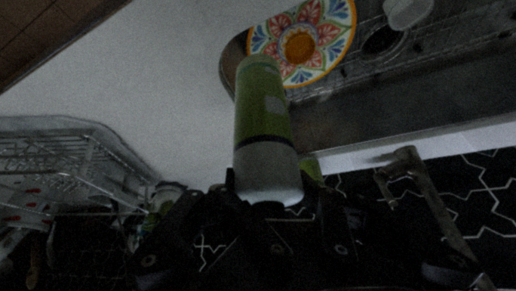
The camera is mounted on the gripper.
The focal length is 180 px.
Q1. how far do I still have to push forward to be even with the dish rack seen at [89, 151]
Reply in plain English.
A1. The approach-axis offset between the TCP and the dish rack seen at [89, 151] is 24.0 centimeters.

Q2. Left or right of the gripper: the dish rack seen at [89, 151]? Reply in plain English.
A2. To bring the tool in line with the dish rack seen at [89, 151], nudge it left.

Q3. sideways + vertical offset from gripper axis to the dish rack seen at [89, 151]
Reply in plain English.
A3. The alignment correction needed for the dish rack seen at [89, 151] in the end effector's frame is 35.2 centimeters left and 4.9 centimeters down.

